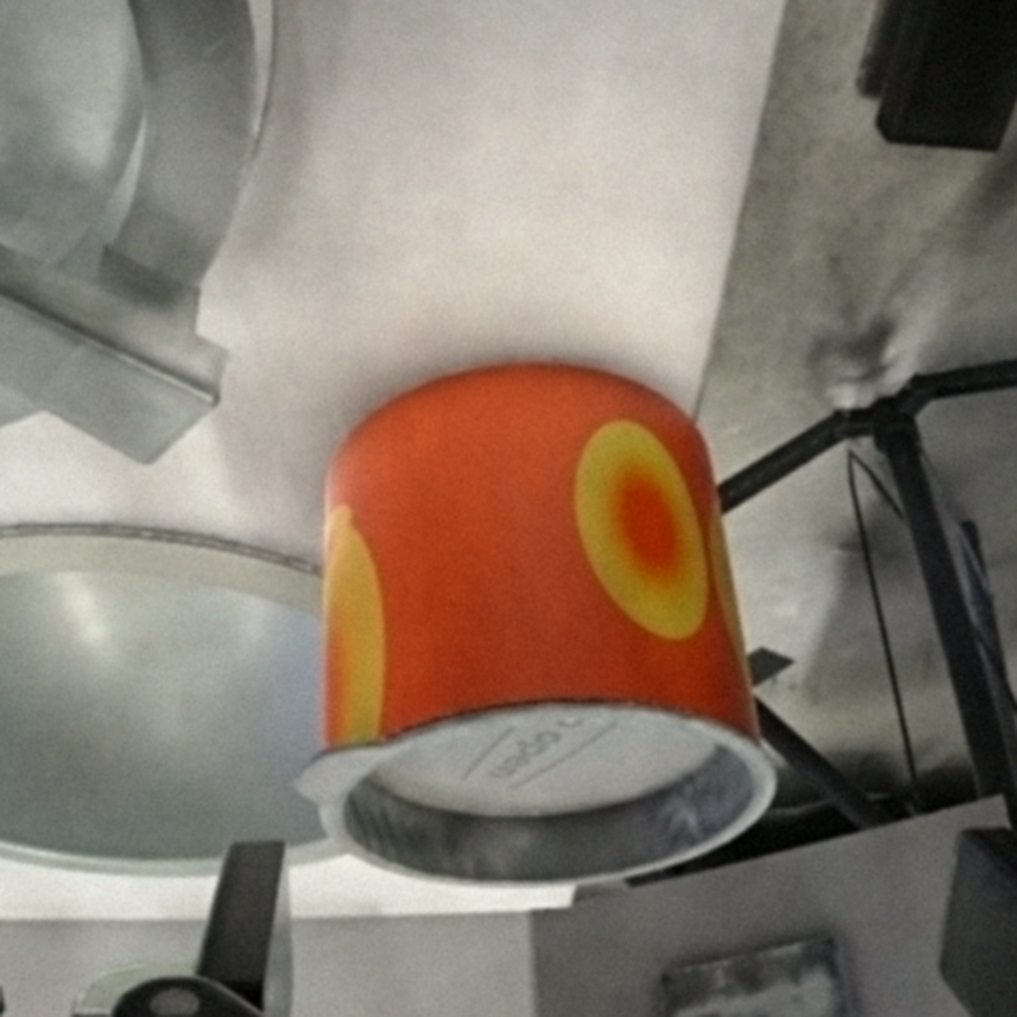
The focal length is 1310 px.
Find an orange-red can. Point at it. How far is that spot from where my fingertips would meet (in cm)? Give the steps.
Where the fingertips would meet: pixel (611, 866), depth: about 17.1 cm
Orange-red can: pixel (480, 484), depth: about 17.7 cm
Forward = object depth - fingertip depth = 17.7 - 17.1 = 0.6 cm
Right of the fingertips: about -1.7 cm
Down from the fingertips: about -5.1 cm
Total distance = sqrt(forward^2 + right^2 + down^2) = sqrt(0.6^2 + (-1.7)^2 + (-5.1)^2) = 5.4 cm
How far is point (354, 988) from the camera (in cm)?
38.8
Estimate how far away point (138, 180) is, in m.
0.140
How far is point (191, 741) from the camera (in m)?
0.355
